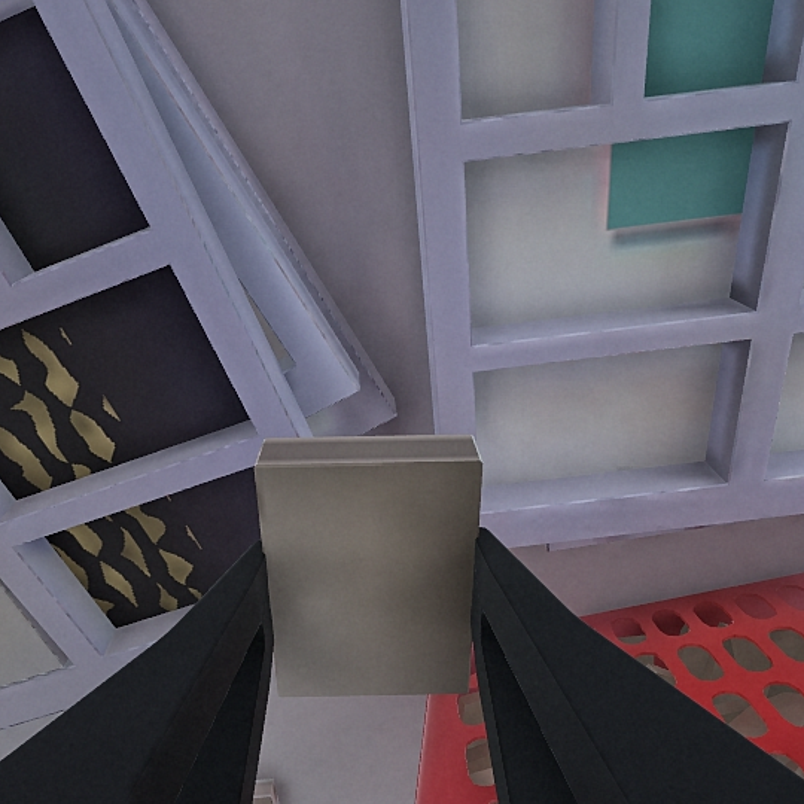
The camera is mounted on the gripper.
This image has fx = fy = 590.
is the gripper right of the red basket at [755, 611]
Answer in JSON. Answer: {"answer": false}
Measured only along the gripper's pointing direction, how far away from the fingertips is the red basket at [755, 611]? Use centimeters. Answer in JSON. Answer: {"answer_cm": 10.8}
